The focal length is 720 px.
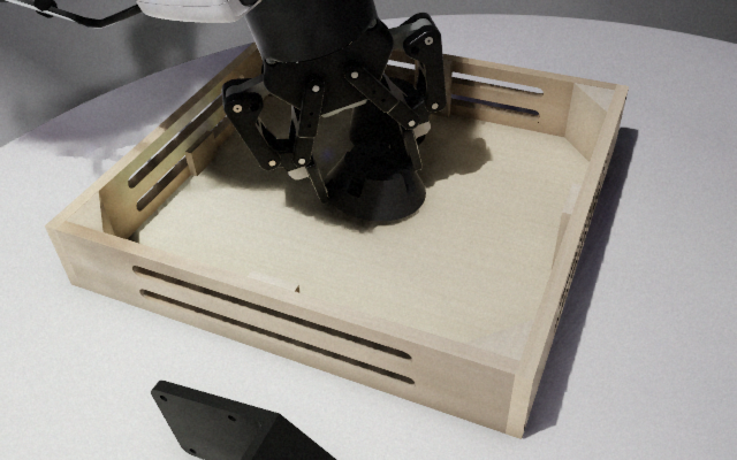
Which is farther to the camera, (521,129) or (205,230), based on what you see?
(521,129)

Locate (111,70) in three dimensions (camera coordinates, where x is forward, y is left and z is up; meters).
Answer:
(1.354, 0.486, 0.301)

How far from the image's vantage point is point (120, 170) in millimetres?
470

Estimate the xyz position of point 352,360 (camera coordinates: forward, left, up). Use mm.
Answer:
(398, 9, -72)

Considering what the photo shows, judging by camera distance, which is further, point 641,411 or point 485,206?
point 485,206

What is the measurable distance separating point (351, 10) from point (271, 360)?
0.666 ft

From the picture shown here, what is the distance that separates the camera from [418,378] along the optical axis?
1.227 ft

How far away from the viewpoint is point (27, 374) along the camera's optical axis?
16.30 inches

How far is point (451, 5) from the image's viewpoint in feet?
3.517

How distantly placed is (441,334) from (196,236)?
18.5cm

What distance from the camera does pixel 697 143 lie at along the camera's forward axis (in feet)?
1.820

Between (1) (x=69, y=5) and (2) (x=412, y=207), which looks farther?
(1) (x=69, y=5)

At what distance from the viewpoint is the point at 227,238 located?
490 mm

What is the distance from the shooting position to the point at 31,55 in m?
1.388

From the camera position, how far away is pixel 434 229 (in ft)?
1.605

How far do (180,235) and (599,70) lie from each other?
39.4 centimetres

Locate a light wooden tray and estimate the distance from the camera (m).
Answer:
(502, 255), 0.468 m

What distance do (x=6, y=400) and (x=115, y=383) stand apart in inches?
2.36
